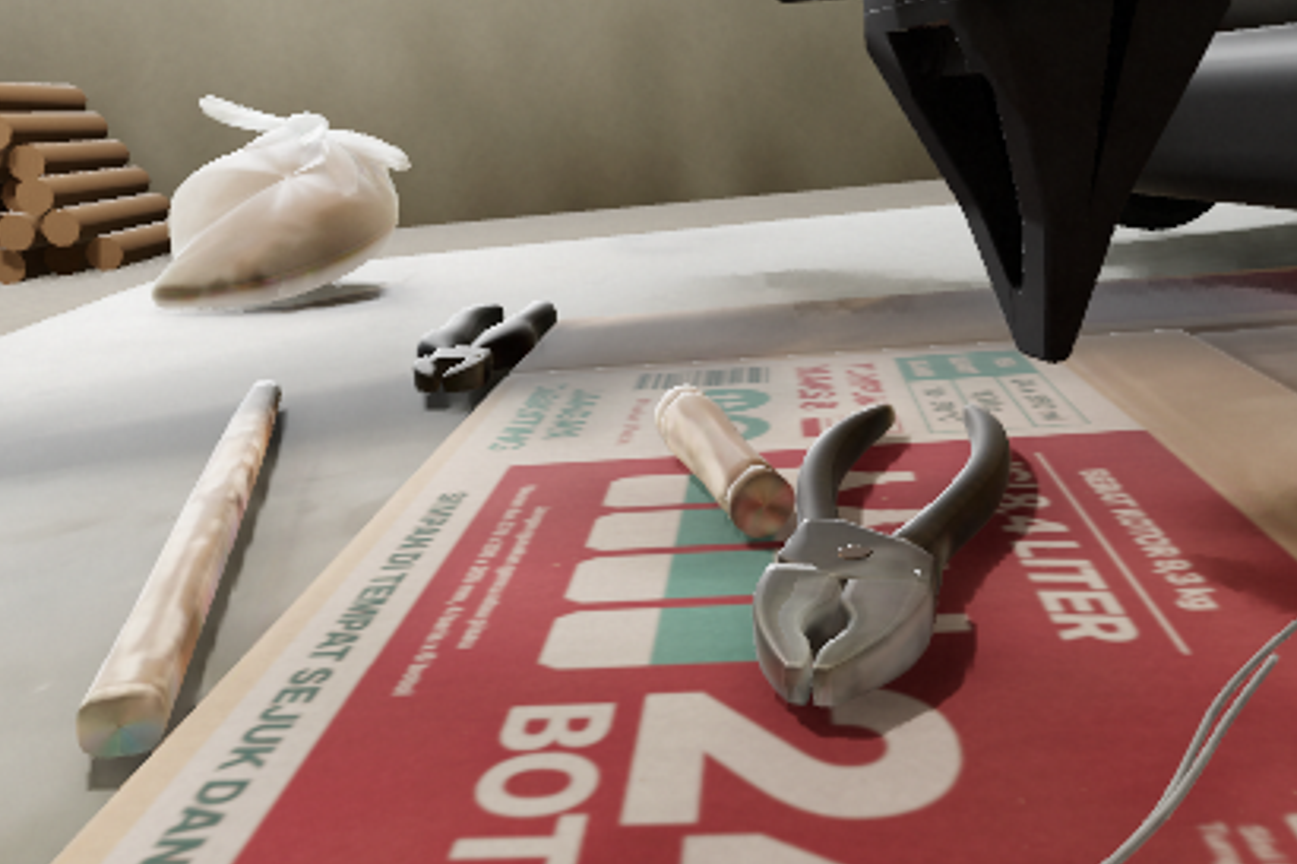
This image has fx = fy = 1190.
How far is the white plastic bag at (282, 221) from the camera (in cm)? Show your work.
True size: about 12.8 cm
Endpoints: (264, 303), (306, 114)
Size in the image = sqrt((306 - 264)^2 + (303 - 114)^2) = 194 px
Depth = focal length * true size / size in the image = 1190 * 12.8 / 194 = 78.5 cm
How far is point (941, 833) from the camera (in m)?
0.152
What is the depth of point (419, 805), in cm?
16.9
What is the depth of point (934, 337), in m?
0.449
